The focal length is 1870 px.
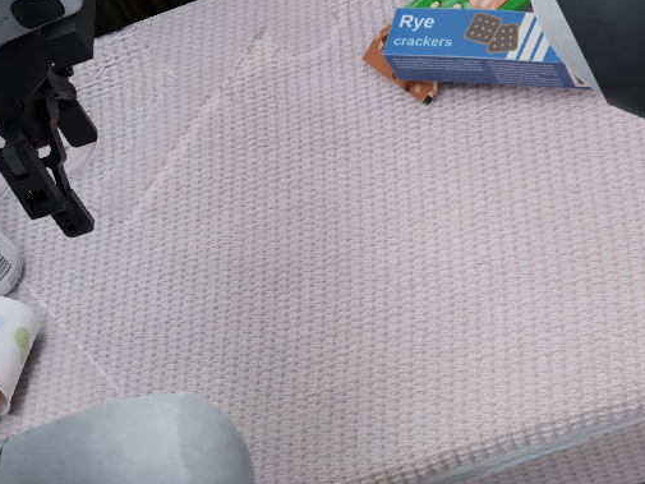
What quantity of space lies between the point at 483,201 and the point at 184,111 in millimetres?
360

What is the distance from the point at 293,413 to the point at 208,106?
1.292ft

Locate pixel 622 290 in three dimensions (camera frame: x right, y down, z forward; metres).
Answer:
(0.237, 0.038, 1.474)

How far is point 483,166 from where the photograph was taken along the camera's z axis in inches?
63.50

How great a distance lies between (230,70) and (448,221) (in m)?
0.337

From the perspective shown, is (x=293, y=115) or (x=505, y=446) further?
(x=293, y=115)

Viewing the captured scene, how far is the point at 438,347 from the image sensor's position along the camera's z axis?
4.950ft

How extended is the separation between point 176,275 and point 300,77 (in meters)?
0.238

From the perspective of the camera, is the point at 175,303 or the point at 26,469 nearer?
the point at 26,469

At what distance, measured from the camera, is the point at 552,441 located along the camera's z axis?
142.8 centimetres

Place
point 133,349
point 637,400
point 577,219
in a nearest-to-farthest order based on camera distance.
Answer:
point 637,400 → point 577,219 → point 133,349

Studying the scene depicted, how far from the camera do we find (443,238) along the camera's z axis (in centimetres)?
158.0

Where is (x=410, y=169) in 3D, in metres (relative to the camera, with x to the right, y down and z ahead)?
(0.078, -0.064, 1.644)

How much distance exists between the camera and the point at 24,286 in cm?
174.1

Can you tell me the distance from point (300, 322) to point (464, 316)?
14.8 cm

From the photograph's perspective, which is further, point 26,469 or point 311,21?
point 311,21

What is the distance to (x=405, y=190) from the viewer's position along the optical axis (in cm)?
163.0

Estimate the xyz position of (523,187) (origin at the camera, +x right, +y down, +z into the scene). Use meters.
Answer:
(0.170, -0.046, 1.581)

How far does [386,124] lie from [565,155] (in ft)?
0.606

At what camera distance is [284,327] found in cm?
158.6

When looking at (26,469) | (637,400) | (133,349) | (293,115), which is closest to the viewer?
(26,469)

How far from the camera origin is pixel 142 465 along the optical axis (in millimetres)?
1021

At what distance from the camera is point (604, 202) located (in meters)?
1.536
